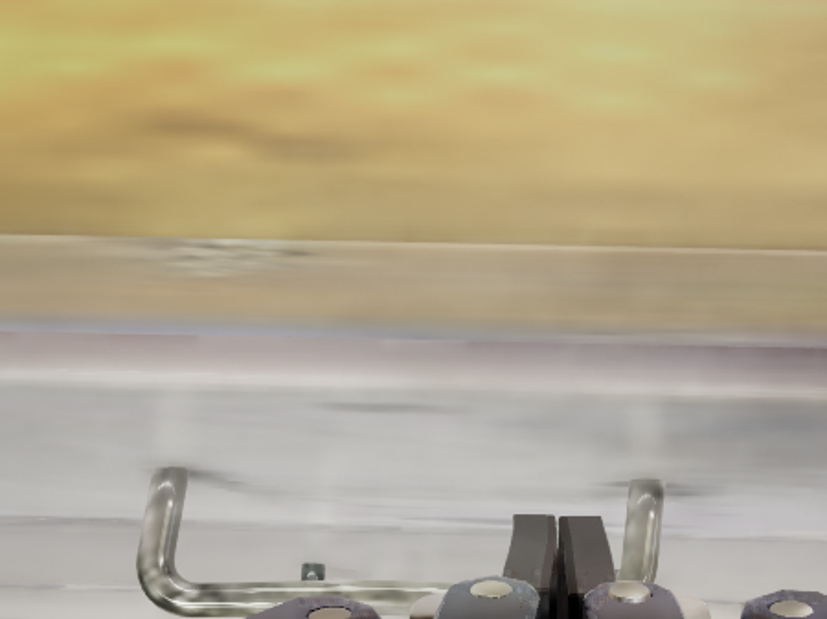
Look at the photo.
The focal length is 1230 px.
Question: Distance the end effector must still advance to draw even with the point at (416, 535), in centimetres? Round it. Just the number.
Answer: 14

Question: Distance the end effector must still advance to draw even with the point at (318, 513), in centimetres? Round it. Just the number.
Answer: 12

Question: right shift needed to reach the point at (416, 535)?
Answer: No

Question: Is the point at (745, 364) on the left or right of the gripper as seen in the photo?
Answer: right

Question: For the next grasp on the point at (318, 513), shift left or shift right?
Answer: left

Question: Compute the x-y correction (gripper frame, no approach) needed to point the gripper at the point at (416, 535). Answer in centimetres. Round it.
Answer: 4 left and 4 down

